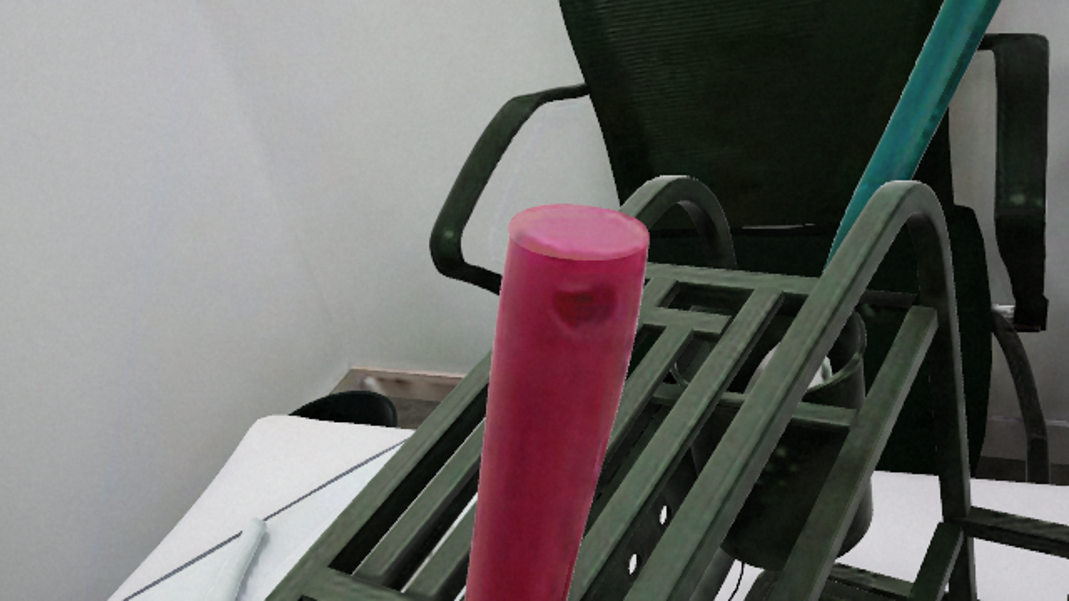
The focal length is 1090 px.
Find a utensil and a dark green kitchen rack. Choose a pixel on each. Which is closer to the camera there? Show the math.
Utensil: pixel (535, 546), depth ≈ 19.9 cm
Dark green kitchen rack: pixel (675, 560), depth ≈ 24.5 cm
Comparison: 19.9 < 24.5
Closer: utensil
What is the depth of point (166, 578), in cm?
68.9
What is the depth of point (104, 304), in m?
1.62
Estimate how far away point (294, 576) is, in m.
0.27
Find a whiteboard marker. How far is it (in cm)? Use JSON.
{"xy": [233, 571], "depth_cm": 65.4}
